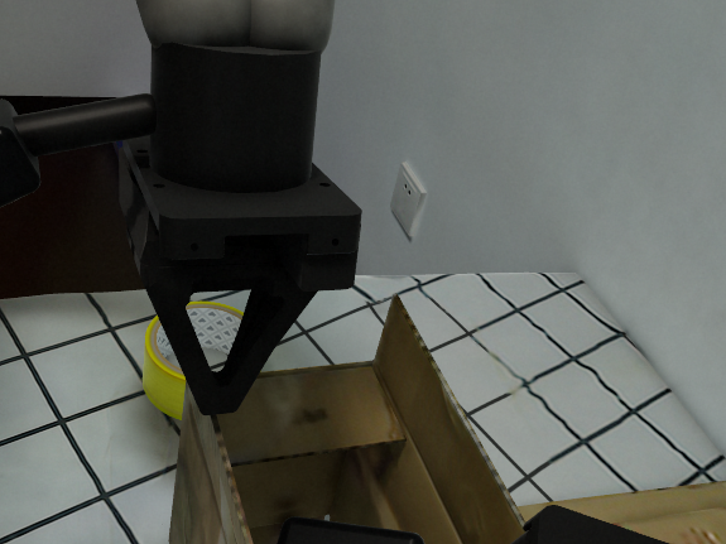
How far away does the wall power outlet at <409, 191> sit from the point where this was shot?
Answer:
Around 130.2 cm.
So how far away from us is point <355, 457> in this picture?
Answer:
Around 50.8 cm.
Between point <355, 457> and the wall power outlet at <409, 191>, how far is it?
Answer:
Around 83.1 cm.
